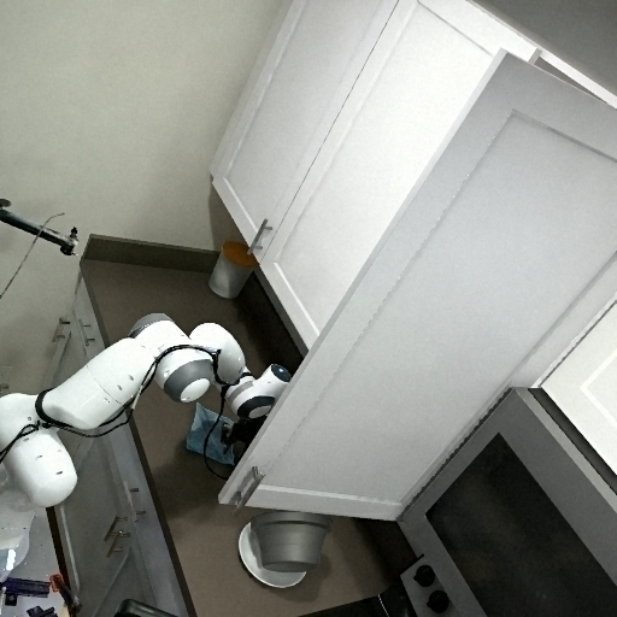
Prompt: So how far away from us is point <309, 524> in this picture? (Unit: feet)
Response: 5.4 feet

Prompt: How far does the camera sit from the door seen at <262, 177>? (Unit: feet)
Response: 6.8 feet

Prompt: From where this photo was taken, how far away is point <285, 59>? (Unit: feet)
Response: 6.6 feet

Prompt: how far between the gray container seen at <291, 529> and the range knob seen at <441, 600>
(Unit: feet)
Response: 1.4 feet

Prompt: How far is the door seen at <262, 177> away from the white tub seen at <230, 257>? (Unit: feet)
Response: 1.7 feet

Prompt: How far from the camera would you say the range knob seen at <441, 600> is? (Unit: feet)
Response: 5.4 feet

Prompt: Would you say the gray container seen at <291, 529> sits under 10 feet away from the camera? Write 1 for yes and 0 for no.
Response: 1

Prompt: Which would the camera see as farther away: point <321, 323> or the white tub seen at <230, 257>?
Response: the white tub seen at <230, 257>

